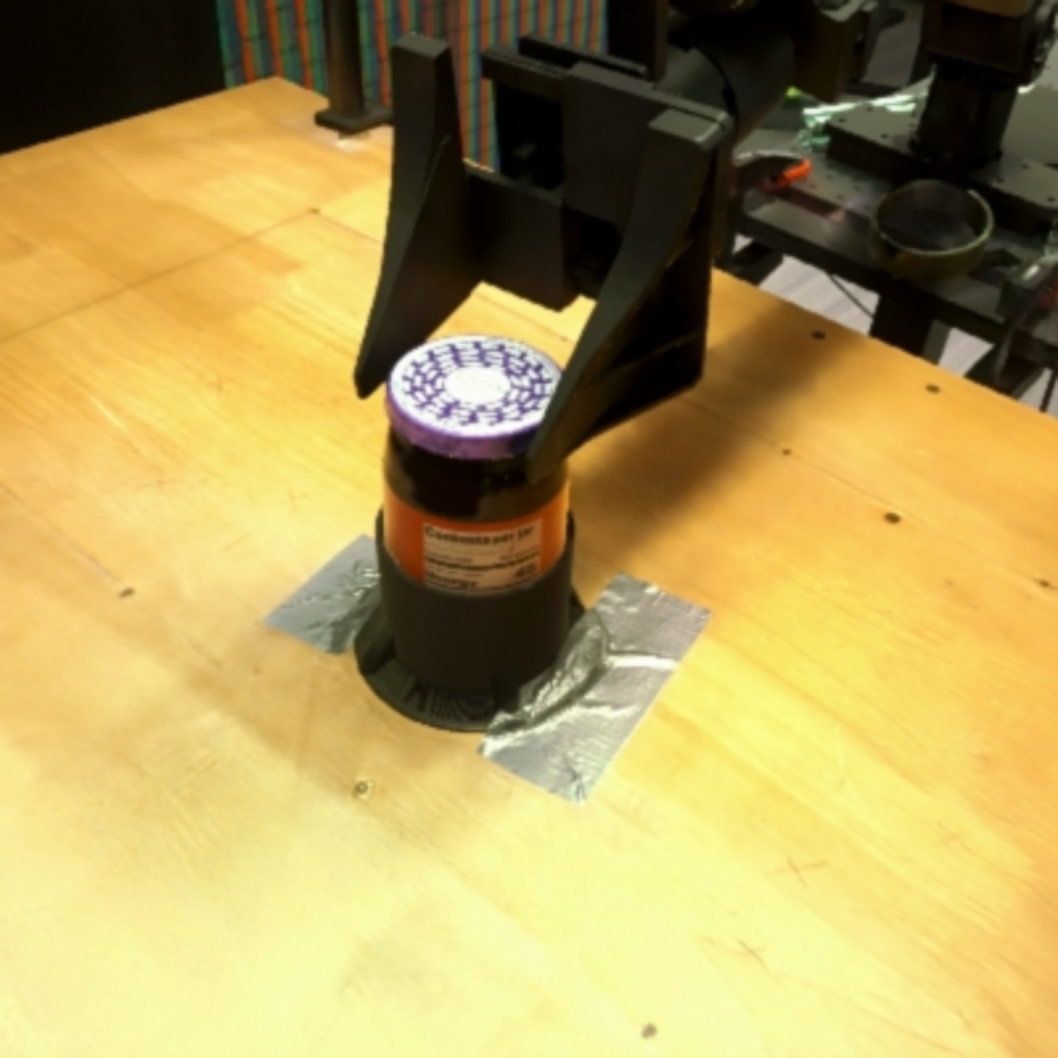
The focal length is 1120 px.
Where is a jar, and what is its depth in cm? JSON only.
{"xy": [464, 501], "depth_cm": 39.2}
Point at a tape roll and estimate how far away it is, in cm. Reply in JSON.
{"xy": [890, 202], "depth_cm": 82.4}
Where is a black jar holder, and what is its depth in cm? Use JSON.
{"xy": [569, 683], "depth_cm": 46.6}
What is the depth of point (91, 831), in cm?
40.7
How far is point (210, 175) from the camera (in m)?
0.81
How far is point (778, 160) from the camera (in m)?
0.86
